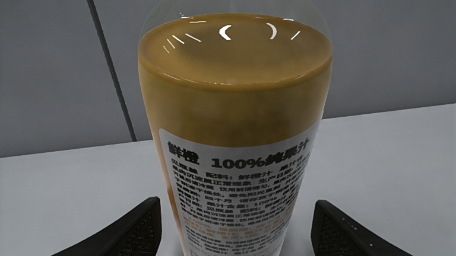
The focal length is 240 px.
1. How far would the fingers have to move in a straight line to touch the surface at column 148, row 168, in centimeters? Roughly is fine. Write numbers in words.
twelve centimetres
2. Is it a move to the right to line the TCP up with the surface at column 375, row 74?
yes
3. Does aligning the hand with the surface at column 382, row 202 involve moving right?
yes
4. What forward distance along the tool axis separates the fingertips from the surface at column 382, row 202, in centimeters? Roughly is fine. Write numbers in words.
six centimetres
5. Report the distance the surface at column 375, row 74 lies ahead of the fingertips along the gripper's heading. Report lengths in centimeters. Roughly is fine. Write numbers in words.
fifteen centimetres
